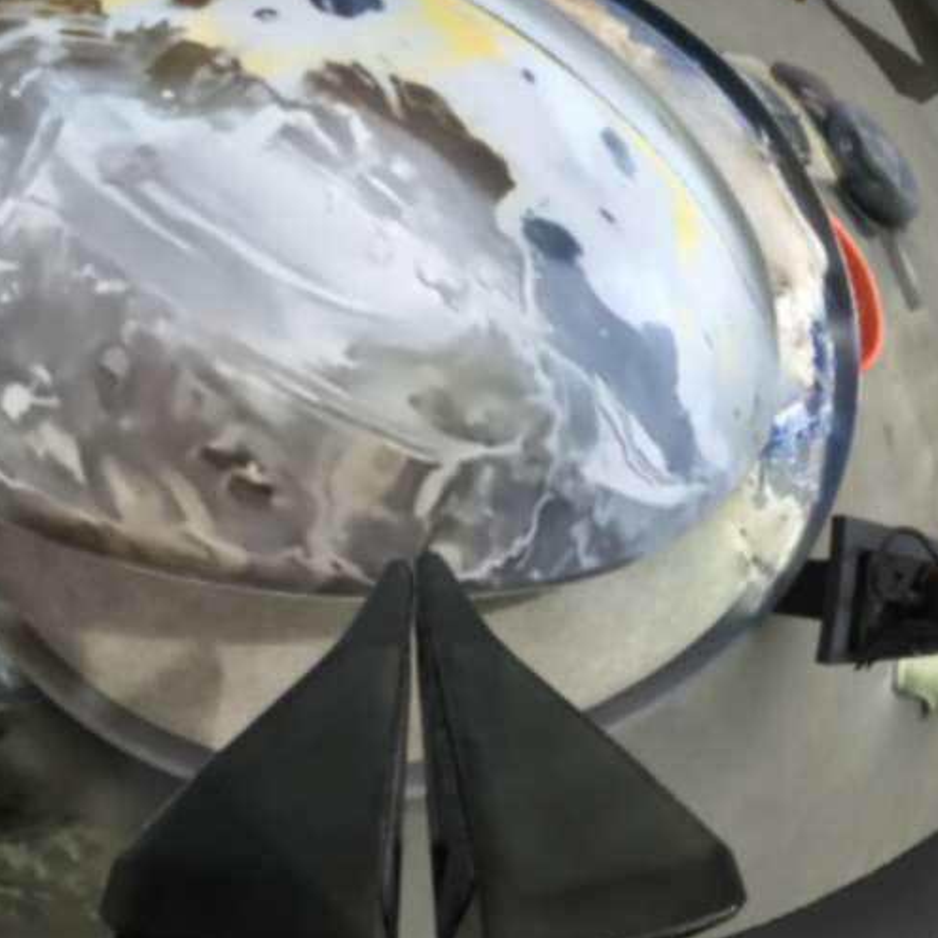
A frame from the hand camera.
Input: If I wanted my jaws lined up with the spot at (637, 450), how far would I slide sideways (cm)?
Output: right: 7.2
Input: If I wanted my jaws lined up with the spot at (554, 33), how far would I slide sideways (cm)?
Output: right: 5.7
Input: If I wanted my jaws lined up with the spot at (65, 582), how far would I slide sideways (cm)?
Output: left: 16.1
Input: how much further forward from the fingertips to the spot at (65, 582)
I need it in cm. Leave out the unit.
Output: 7.1
